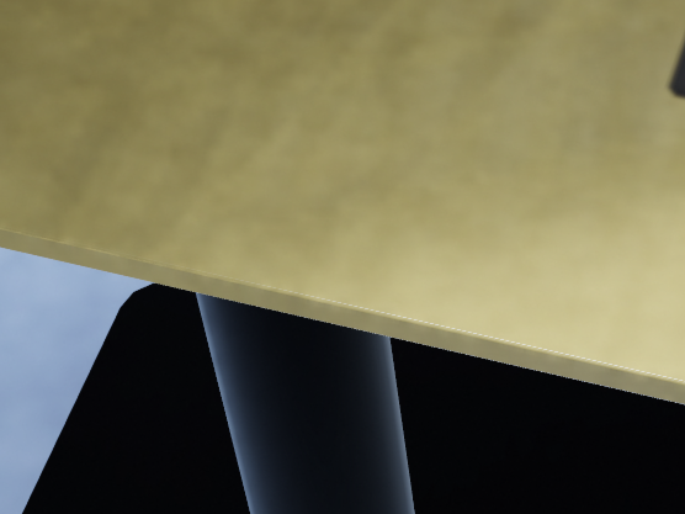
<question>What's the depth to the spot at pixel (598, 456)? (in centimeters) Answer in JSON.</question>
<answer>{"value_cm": 120.0}</answer>
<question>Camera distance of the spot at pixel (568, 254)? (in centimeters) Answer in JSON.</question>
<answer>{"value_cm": 37.3}</answer>
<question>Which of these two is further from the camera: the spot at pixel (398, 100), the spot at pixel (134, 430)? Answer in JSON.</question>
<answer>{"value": "spot at pixel (134, 430)"}</answer>
